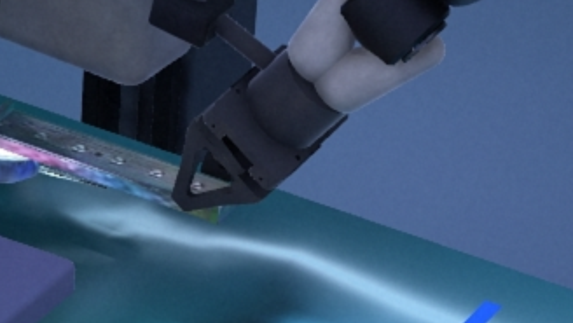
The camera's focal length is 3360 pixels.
How far away from the viewer does the point at (343, 56) sit? Measure in centimetres. Round it.
About 212 centimeters.
What's the distance between the point at (119, 46) and the point at (343, 56)? Measure in centimetres. Round it.
About 42 centimeters.
The point at (159, 142) and the point at (152, 182): which is further from the camera?
It would be the point at (159, 142).
Tell me how far it is between the point at (35, 152) and the point at (7, 124). Measure in centimetres. Round it.
Around 3 centimeters.
ok so the point at (252, 39) and the point at (119, 46), which one is further away from the camera in this shot
The point at (119, 46) is more distant.
Need depth of the point at (7, 124) from the camera. Measure in centimetres. Round it.
It's roughly 227 centimeters from the lens.
If you measured straight from the point at (159, 142) to the point at (152, 182) with a ruler, what would you get? Measure in centimetres. Round it.
approx 46 centimeters
